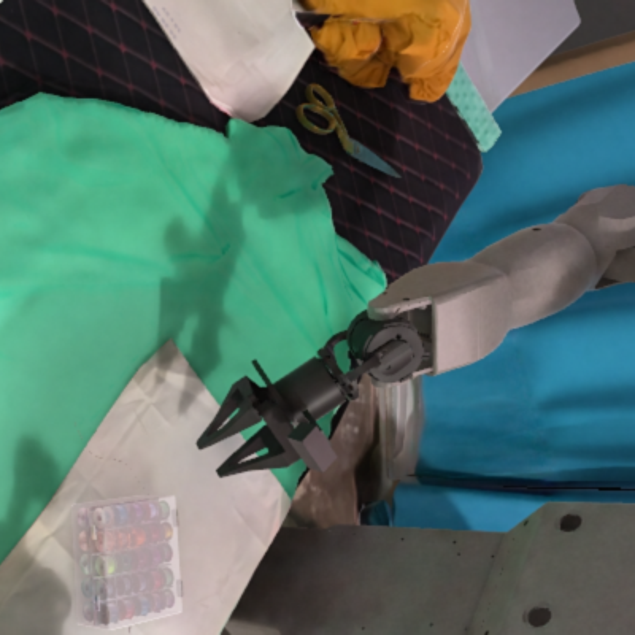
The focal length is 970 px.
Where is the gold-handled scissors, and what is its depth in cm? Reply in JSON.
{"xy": [357, 150], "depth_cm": 138.0}
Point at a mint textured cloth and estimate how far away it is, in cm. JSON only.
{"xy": [467, 105], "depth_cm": 159.7}
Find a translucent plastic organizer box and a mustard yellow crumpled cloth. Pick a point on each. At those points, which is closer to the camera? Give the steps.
Translucent plastic organizer box: pixel (126, 569), depth ≈ 95.8 cm
Mustard yellow crumpled cloth: pixel (345, 48), depth ≈ 133.1 cm
Compare the depths: 95.8 < 133.1
Closer: translucent plastic organizer box
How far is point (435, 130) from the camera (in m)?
1.552
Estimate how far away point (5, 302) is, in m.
0.946
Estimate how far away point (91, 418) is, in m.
1.018
